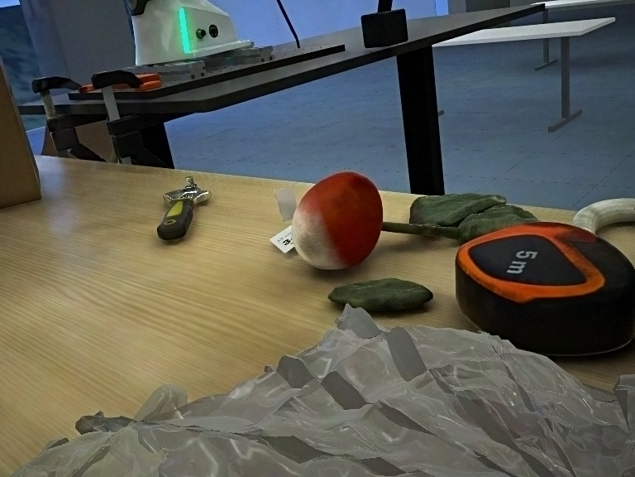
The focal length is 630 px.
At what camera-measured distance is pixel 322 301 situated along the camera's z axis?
0.433 m

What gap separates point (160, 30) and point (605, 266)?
38.17 inches

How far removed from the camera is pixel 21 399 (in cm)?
37.3

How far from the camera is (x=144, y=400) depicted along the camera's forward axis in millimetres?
352

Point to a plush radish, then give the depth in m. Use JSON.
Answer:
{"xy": [346, 213], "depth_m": 0.437}

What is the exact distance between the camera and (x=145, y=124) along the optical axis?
3.299ft

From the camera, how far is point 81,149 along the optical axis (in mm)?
1164

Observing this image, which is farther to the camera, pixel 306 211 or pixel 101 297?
pixel 101 297

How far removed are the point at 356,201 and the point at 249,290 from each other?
0.104 metres

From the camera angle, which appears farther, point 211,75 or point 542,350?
point 211,75

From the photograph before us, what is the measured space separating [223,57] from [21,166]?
0.520 metres

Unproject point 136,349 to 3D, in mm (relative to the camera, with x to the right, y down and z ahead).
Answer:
(-117, 72, 409)

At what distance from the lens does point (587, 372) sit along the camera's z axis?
314 mm

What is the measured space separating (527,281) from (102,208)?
1.834 ft

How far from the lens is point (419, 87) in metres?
1.770

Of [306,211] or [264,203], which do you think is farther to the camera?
[264,203]

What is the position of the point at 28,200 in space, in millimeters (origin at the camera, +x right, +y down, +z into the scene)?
(-380, -49, 832)

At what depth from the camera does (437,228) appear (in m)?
0.484

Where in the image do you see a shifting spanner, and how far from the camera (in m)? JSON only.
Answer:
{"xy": [174, 230], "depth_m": 0.585}
